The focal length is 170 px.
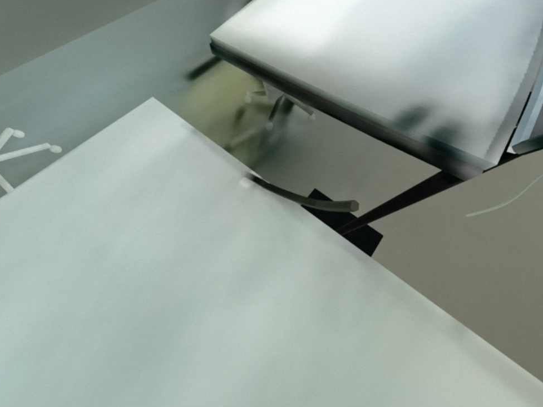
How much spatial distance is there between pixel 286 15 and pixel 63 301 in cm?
36.8

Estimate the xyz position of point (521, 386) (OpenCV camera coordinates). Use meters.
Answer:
(0.210, 0.154, 0.151)

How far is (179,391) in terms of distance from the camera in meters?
0.145

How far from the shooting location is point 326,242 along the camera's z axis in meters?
0.190

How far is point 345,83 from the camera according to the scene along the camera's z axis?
0.431 ft

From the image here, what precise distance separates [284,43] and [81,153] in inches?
11.70

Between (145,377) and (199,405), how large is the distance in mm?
53

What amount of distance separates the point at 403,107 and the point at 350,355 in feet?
0.679

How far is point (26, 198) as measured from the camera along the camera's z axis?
204 millimetres

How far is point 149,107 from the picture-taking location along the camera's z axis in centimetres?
26.0

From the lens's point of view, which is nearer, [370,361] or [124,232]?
[370,361]

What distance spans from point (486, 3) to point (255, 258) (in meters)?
0.311

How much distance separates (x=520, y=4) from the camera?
0.145 meters

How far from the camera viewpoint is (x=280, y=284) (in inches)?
6.87

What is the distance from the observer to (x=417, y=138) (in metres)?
0.114

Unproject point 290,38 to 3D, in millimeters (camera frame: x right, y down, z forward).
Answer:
(17, -155, 157)

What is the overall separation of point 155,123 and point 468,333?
43.8 centimetres

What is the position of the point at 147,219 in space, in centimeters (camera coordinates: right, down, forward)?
(-14.7, 1.9, 19.6)

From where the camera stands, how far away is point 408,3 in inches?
6.27

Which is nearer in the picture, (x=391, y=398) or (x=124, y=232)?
(x=391, y=398)
